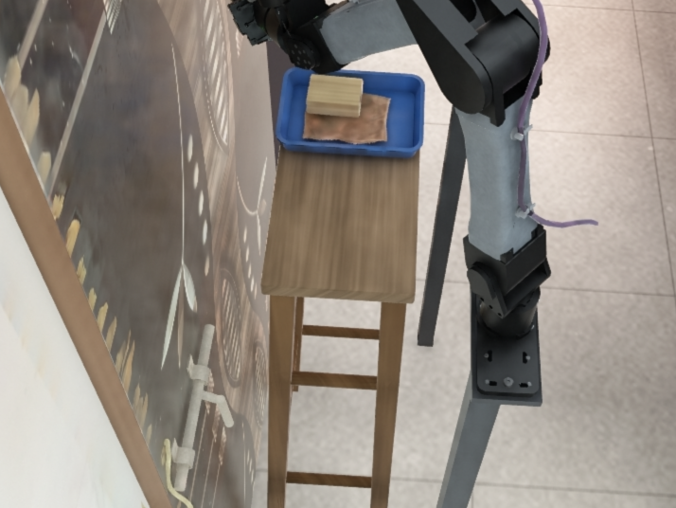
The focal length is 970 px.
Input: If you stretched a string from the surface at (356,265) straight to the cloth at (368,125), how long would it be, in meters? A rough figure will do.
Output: 0.3 metres
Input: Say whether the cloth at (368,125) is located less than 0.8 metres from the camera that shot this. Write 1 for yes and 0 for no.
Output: 0
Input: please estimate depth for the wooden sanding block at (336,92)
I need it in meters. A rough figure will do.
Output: 1.6 metres
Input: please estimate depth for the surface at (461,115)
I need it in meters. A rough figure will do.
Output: 0.9 metres
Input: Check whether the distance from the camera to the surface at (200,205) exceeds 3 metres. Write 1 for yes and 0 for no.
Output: 0
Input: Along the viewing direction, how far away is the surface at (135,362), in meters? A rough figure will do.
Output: 1.2 metres
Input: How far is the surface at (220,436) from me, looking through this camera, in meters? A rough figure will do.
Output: 1.8 metres
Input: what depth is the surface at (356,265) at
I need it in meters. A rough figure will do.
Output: 1.5 metres
